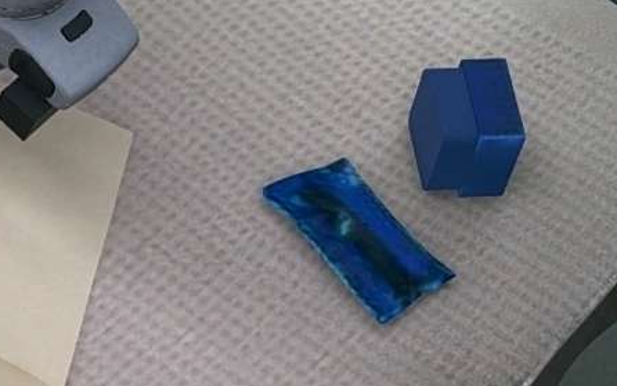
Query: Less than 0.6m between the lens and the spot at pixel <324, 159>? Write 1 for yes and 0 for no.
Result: 0
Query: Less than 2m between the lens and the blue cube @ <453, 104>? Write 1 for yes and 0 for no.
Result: 1
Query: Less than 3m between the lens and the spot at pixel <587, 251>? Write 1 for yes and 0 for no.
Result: 1
